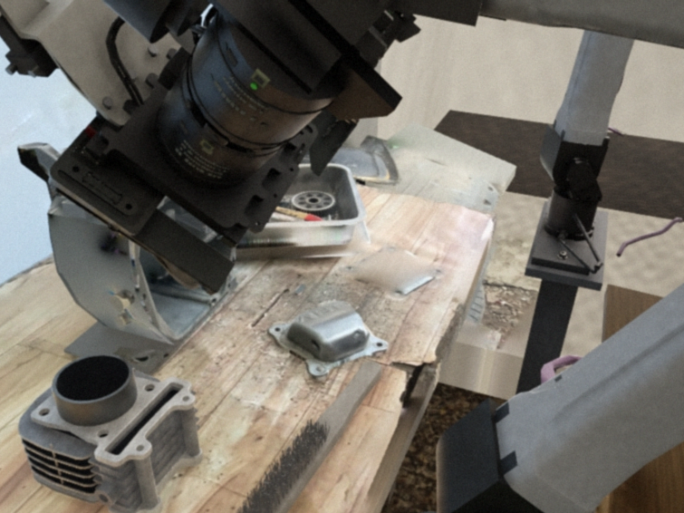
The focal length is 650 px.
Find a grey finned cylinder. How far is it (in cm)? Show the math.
Position in the image: (130, 431)
Opposite edges: (37, 397), (184, 466)
Size in the image = √((184 − 37)² + (466 − 397)²) = 162 px
Real size ≈ 13.2 cm
Depth = focal length × real size / size in the image = 650 × 13.2 / 162 = 53.0 cm
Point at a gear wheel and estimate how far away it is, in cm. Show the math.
Position in the image: (317, 208)
Opposite edges: (291, 196), (336, 209)
Size in the image = √((336 − 291)² + (209 − 196)²) = 47 px
Real size ≈ 7.4 cm
Depth = focal length × real size / size in the image = 650 × 7.4 / 47 = 102.3 cm
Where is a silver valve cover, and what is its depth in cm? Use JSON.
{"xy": [339, 324], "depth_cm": 68.4}
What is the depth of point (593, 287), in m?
0.832
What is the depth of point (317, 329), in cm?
67.6
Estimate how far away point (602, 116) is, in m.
0.811
